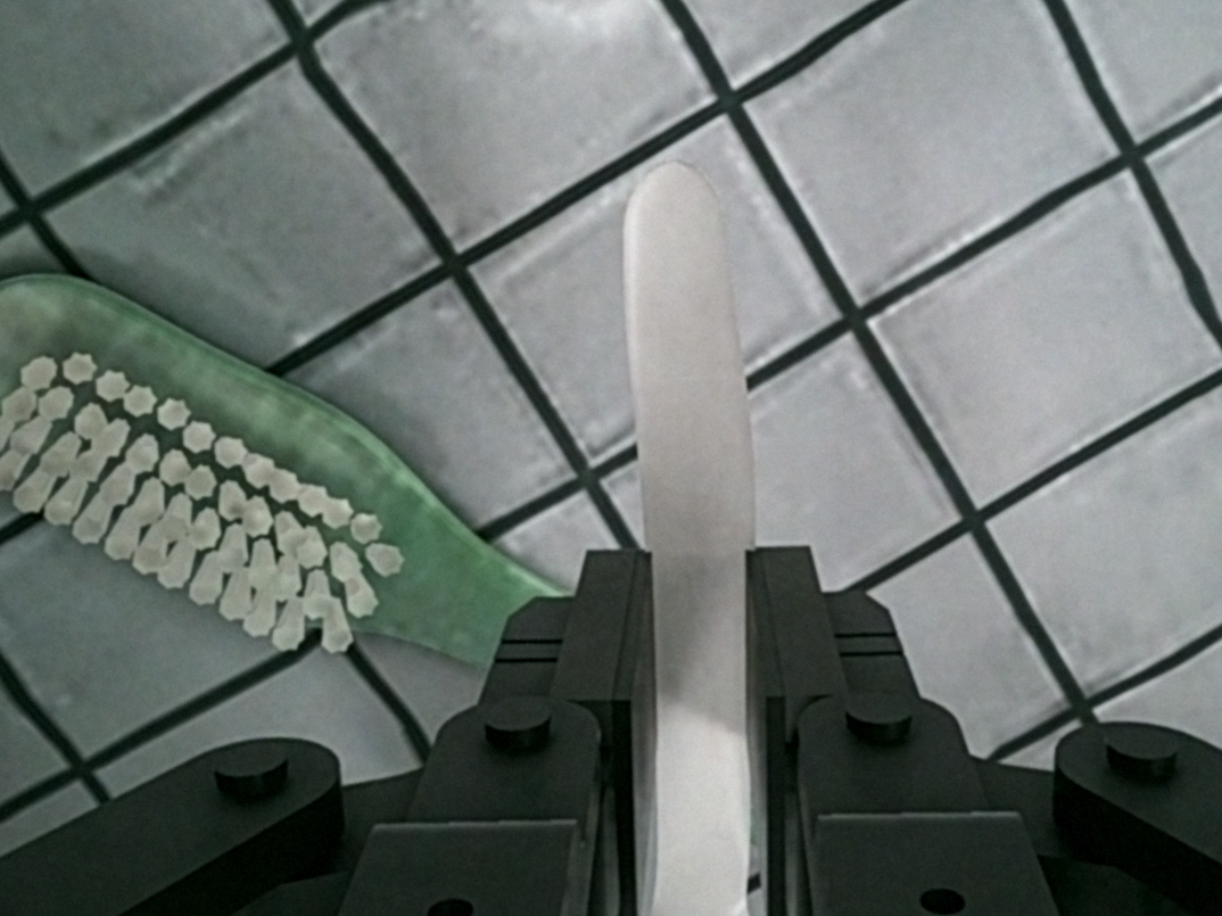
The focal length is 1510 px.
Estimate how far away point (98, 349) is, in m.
0.220
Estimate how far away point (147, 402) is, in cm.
21.1
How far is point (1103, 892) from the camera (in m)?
0.103
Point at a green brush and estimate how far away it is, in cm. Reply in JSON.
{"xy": [297, 541], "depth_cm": 21.8}
